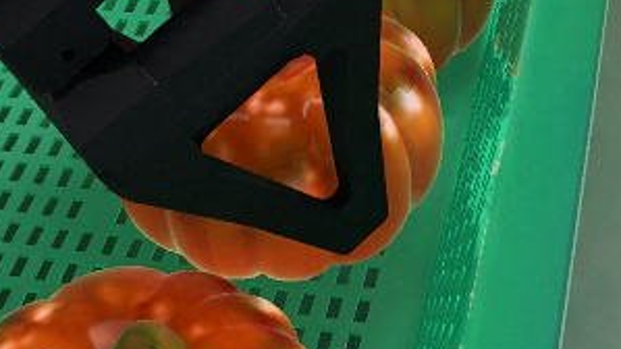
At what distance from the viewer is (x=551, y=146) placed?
0.256m

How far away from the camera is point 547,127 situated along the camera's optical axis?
0.259 meters

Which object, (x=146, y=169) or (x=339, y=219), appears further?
(x=339, y=219)

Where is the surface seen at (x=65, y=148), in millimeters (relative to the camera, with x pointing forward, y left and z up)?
(421, 73, 8)

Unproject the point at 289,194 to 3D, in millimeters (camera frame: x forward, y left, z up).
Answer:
(303, 4, -4)

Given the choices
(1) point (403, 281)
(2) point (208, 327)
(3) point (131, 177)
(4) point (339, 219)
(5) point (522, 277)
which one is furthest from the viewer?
(1) point (403, 281)

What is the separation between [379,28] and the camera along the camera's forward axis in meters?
0.282

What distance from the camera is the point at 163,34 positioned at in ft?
0.895

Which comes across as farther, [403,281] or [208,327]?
[403,281]

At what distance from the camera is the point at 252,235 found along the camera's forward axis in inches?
12.76

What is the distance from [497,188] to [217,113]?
55 millimetres

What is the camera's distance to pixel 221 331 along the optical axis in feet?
0.962

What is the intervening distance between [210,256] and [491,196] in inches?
3.77

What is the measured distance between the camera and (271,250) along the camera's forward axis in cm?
32.4

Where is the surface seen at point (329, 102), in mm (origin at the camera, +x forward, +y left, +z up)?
(301, -4, 15)

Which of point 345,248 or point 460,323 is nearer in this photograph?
point 460,323

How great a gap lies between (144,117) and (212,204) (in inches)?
1.29

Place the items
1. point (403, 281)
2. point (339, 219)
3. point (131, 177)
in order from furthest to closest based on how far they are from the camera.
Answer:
point (403, 281) > point (339, 219) > point (131, 177)

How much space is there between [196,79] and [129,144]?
0.017 m

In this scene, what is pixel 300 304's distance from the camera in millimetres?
370

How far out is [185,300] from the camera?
301 millimetres

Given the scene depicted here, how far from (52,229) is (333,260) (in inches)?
3.85

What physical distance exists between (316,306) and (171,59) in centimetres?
12.0
